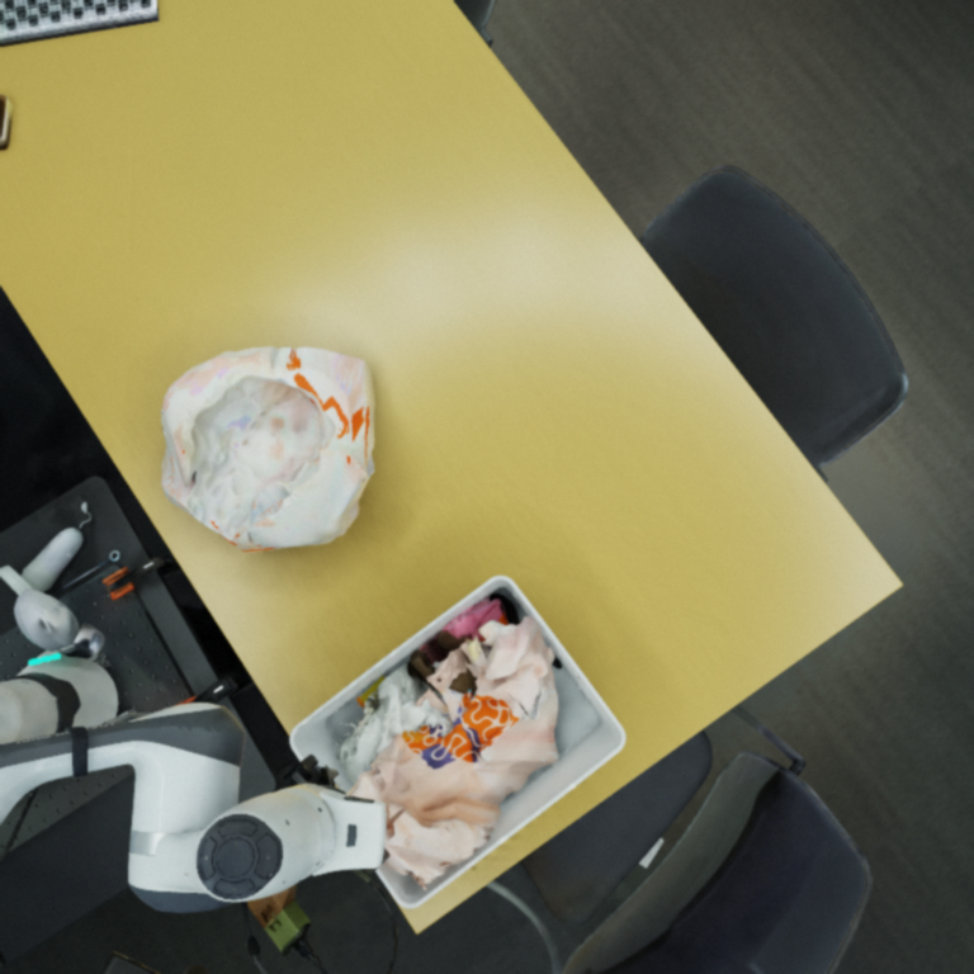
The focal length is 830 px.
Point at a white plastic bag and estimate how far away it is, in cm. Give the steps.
Location: (246, 452)
Opposite edges: (164, 449), (372, 449)
Span in pixels = 372 - 164 = 208 px
Real span ~ 33.5 cm
Depth = focal length * real span / span in pixels = 830 * 33.5 / 208 = 133.7 cm
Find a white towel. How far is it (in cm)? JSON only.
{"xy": [405, 690], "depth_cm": 123.1}
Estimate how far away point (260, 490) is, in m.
1.30
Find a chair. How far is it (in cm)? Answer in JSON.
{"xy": [736, 901], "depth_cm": 120.3}
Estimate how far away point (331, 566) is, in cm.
131.4
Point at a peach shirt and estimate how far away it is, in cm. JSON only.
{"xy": [434, 812], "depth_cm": 112.2}
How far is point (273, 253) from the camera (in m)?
1.38
